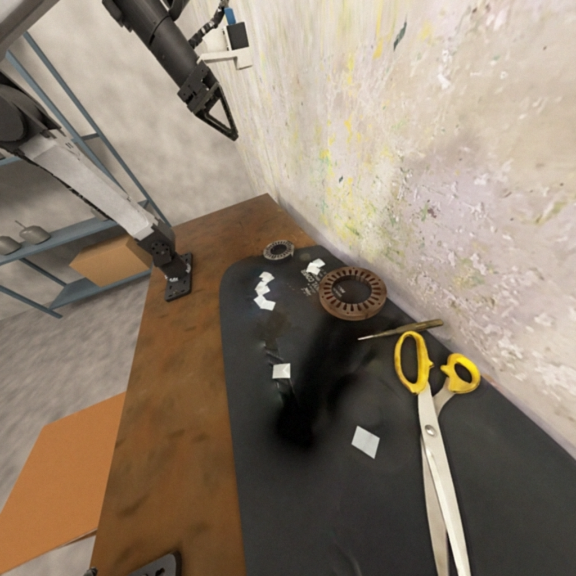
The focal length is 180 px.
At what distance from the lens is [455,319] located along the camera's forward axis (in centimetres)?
28.8

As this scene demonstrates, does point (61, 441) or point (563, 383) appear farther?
point (61, 441)

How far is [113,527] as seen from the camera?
8.93 inches

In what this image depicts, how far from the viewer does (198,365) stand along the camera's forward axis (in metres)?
0.348

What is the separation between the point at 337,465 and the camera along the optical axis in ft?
0.724

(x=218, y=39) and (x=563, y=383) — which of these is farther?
(x=218, y=39)

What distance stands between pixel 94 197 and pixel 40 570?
1.437 m

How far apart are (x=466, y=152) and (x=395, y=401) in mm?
307

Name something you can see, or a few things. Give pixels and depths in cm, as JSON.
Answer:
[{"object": "black work mat", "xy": [297, 482], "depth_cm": 21.8}, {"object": "yellow handled scissors", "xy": [440, 494], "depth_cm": 18.9}, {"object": "slotted metal ring plate", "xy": [283, 260], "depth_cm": 48.1}]

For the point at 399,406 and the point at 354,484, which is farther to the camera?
the point at 399,406

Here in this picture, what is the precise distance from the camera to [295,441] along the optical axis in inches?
9.58

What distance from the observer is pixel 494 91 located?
0.525 ft

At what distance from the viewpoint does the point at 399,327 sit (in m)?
0.307

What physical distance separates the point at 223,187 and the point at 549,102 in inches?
81.38

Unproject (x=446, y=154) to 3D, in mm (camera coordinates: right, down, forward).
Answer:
(183, -154, 211)

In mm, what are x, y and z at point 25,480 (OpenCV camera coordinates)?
(-762, 558, 530)

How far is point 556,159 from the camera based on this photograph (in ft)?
0.477

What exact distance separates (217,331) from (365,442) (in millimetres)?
312
